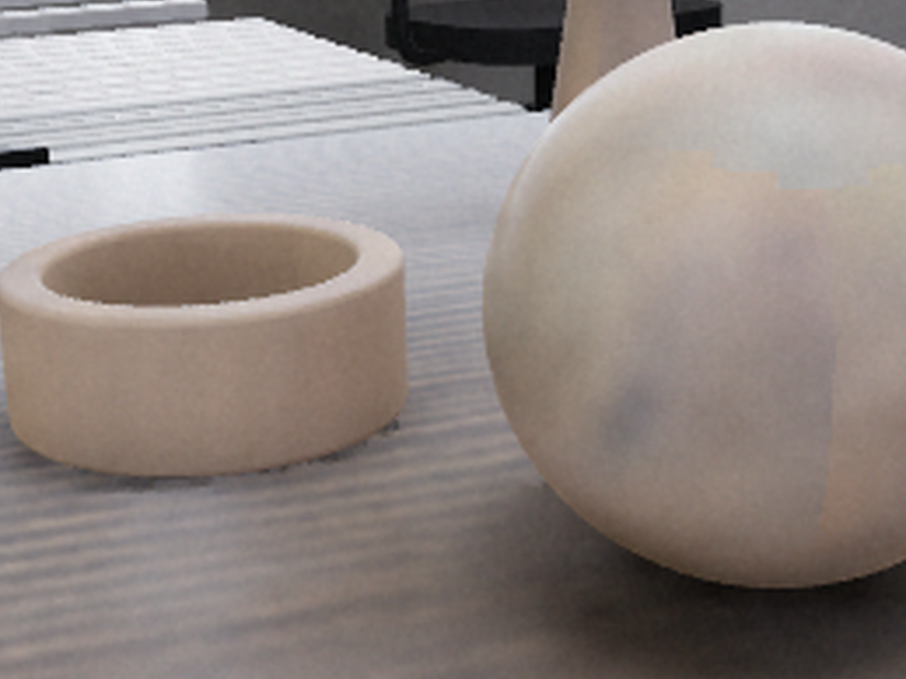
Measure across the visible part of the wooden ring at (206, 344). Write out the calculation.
True span ≈ 3.8 cm
Edges: (4, 359), (405, 331)
Span in the image = √((405 - 4)² + (359 - 331)²) = 402 px
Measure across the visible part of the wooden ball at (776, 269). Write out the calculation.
True span ≈ 3.8 cm
Edges: (776, 24), (776, 588)
Span in the image = 588 - 24 = 564 px
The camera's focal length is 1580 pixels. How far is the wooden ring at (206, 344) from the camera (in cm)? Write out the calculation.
Distance from the camera = focal length · true span / span in the image = 1580 · 3.8 / 402 = 14.9 cm
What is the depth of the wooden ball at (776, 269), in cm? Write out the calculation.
Distance from the camera = focal length · true span / span in the image = 1580 · 3.8 / 564 = 10.6 cm
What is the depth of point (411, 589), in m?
0.120
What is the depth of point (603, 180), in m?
0.105
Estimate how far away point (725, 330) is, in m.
0.098
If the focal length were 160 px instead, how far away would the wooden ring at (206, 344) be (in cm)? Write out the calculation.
Distance from the camera = focal length · true span / span in the image = 160 · 3.8 / 402 = 1.5 cm
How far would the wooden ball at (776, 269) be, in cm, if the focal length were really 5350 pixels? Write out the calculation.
Distance from the camera = focal length · true span / span in the image = 5350 · 3.8 / 564 = 36.0 cm
